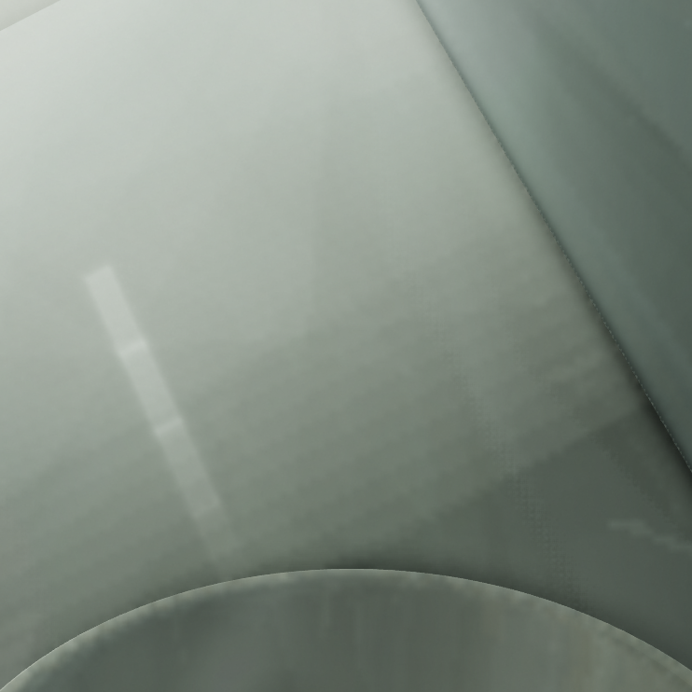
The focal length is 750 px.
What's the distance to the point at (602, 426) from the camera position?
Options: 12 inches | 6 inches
6 inches

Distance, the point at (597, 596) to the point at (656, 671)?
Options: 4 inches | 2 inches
2 inches

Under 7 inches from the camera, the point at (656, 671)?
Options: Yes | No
Yes

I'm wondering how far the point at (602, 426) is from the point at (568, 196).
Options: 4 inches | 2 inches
2 inches

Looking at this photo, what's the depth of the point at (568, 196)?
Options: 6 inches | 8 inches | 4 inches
6 inches

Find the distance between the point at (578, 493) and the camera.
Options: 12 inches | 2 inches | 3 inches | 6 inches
6 inches

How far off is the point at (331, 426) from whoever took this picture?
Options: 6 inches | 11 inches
6 inches

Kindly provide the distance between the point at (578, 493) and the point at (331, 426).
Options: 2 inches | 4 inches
2 inches

